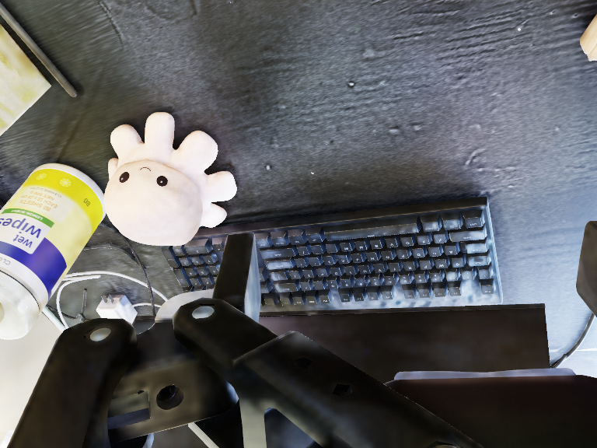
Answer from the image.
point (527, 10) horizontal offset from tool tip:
right by 7 inches
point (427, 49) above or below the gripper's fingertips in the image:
above
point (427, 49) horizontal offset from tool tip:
right by 4 inches
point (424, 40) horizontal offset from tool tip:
right by 3 inches
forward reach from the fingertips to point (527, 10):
16 inches
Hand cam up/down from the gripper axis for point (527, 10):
up
